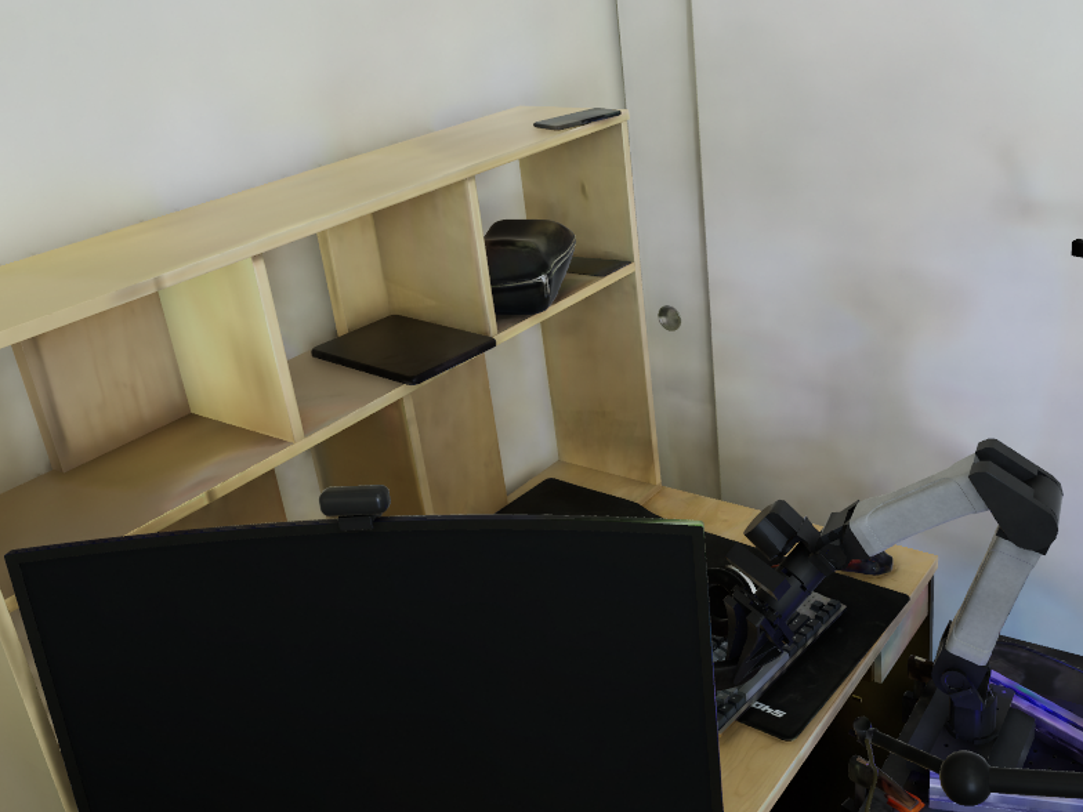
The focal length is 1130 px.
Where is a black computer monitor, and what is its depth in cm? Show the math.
Pixel: (191, 733)
Opposite edges: (51, 717), (714, 683)
Apparent size = sqrt((714 - 51)**2 + (717 - 683)**2) = 664 px
True size ~ 72.6 cm
Depth = focal length * true size / apparent size = 1130 * 72.6 / 664 = 123.6 cm
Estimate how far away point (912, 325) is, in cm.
221.5
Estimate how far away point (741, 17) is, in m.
2.173
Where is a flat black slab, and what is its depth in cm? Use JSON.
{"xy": [394, 337], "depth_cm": 178.0}
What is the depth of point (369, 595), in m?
1.201
